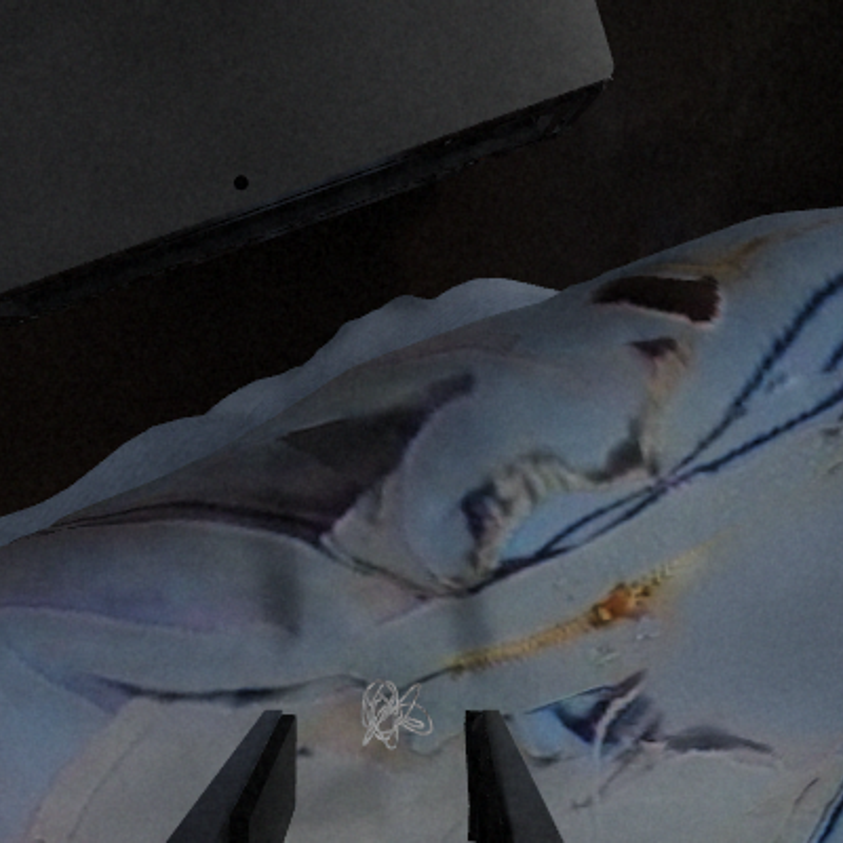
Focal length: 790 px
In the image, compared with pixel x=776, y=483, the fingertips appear lower.
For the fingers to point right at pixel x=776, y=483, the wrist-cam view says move up.
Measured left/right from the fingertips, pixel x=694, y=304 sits 7.1cm to the right.
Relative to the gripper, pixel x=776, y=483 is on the right.
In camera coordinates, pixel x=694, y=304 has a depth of 18.0cm.
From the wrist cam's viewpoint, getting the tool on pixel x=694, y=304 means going up.
